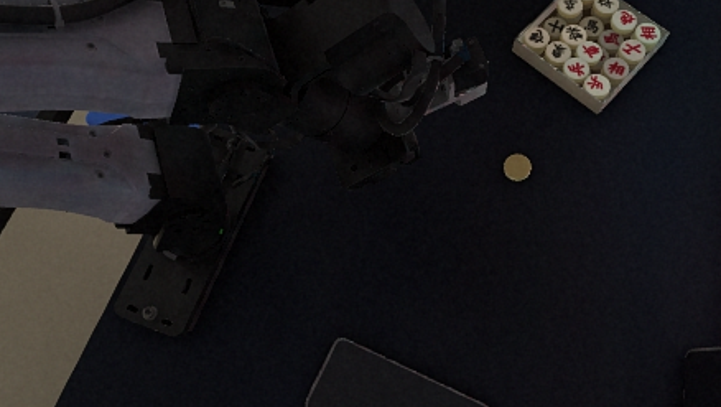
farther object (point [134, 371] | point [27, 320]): Point [27, 320].
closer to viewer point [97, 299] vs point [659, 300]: Point [659, 300].
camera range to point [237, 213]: 24.8 in.
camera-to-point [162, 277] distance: 24.2 in.
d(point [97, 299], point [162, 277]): 35.1 in.
